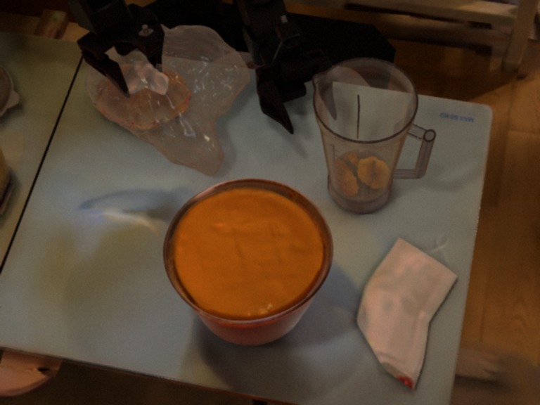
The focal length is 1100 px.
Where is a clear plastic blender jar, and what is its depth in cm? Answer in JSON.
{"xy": [366, 88], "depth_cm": 146.4}
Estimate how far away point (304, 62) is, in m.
1.58
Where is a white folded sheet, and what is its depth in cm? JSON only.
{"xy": [403, 316], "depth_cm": 145.9}
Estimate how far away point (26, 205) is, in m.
1.58
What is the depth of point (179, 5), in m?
2.53
